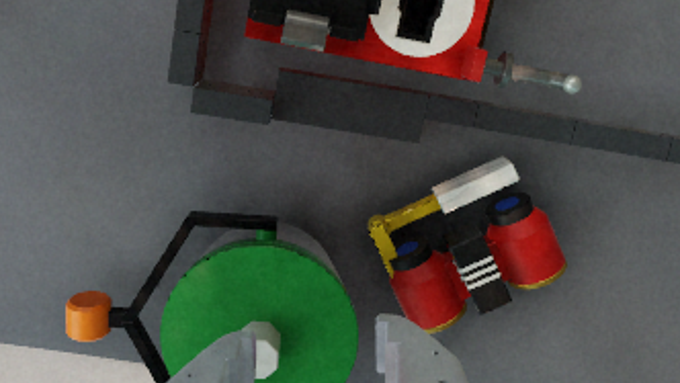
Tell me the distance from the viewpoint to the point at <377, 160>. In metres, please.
0.222 m

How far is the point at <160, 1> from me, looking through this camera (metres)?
0.203 m

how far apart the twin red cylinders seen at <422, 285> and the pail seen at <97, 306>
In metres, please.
0.099 m

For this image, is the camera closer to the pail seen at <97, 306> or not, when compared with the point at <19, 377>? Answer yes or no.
Yes

